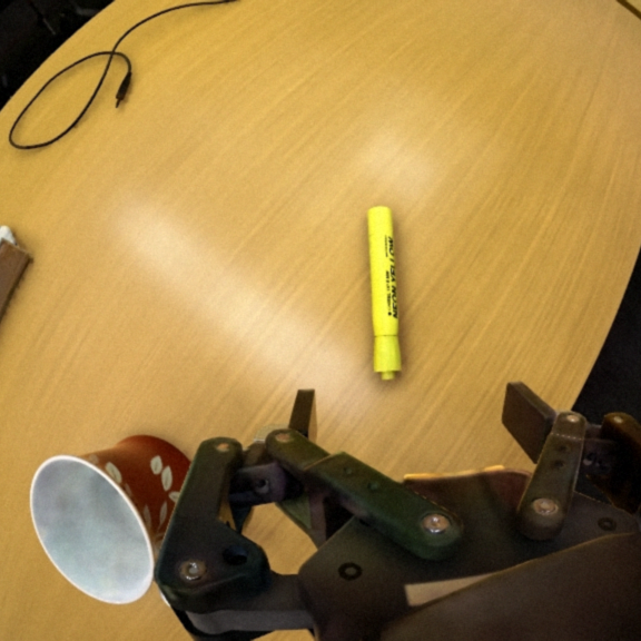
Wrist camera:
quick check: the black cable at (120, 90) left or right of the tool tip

Left.

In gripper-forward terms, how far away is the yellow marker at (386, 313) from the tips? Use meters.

Approximately 0.077 m.

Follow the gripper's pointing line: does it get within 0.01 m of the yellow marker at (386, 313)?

No.

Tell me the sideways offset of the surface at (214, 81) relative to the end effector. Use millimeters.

Best guess: 154 mm left.

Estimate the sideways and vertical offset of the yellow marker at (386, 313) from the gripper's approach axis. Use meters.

Move 0.001 m left and 0.022 m up.

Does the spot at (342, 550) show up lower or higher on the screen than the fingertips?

In the camera image, the spot at (342, 550) appears lower than the fingertips.

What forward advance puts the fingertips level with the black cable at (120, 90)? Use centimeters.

About 16.9 cm, forward only.

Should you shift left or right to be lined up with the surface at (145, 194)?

That's left.

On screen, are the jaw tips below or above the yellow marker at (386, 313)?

The jaw tips appear below the yellow marker at (386, 313) in the picture.

